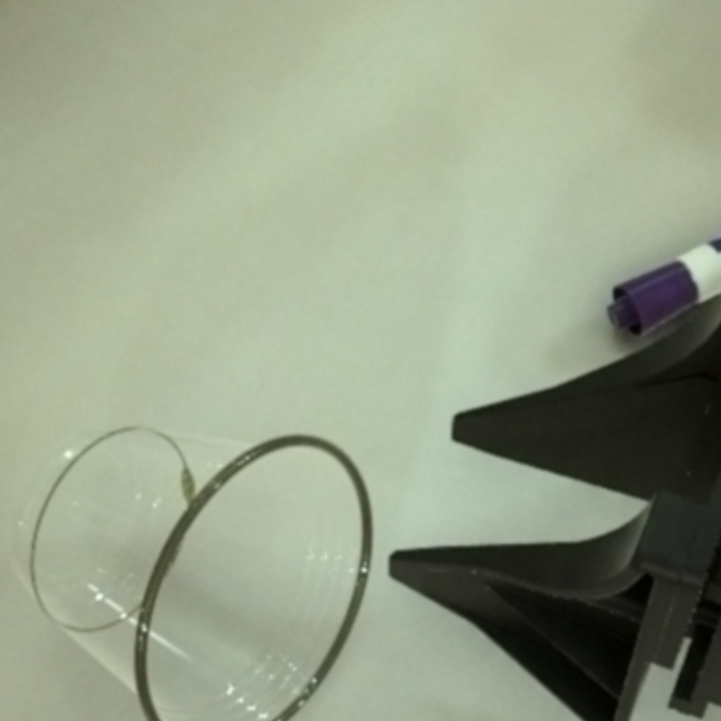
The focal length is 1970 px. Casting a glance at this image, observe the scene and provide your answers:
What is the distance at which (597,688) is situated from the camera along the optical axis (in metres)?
0.532

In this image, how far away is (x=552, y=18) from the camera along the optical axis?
0.718 meters

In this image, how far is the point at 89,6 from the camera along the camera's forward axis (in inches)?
29.08

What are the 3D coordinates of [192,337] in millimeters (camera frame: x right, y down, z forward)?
(-55, -7, 659)

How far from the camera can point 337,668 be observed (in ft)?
1.941

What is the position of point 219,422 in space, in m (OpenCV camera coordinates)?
(-0.045, 0.020, 0.641)

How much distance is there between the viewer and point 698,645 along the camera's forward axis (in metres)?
0.527

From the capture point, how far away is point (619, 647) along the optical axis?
20.31 inches

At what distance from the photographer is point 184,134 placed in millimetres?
704

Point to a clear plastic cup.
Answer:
(168, 607)

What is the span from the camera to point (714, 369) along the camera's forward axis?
1.660 feet
